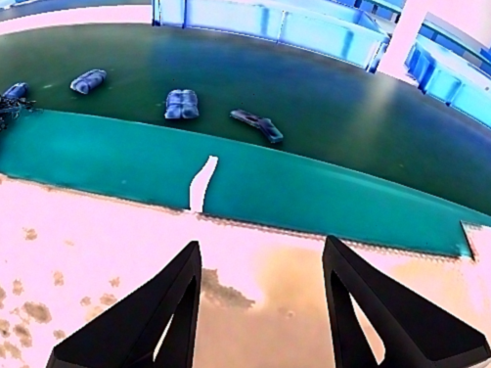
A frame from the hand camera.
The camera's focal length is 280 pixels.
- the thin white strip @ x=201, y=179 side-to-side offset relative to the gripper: 44mm left.
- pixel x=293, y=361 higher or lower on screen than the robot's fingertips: Lower.
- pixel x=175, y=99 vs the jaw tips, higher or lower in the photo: Higher.
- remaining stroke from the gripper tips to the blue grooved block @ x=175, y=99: 221mm.
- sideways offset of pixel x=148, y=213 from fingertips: 79mm left.
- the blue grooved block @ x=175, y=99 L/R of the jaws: Left.
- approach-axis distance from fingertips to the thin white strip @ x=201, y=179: 109mm.
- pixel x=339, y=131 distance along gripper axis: 237mm.
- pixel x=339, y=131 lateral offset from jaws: 107mm right.
